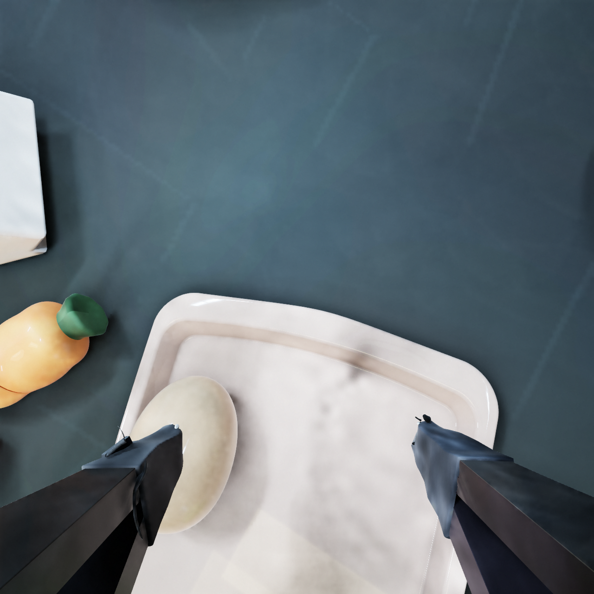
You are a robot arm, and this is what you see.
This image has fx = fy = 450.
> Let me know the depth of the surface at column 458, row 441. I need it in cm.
11.2
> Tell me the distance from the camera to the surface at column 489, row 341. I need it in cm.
18.4
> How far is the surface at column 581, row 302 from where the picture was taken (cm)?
17.9
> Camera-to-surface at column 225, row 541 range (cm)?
19.2
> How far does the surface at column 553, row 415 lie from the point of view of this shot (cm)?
17.6
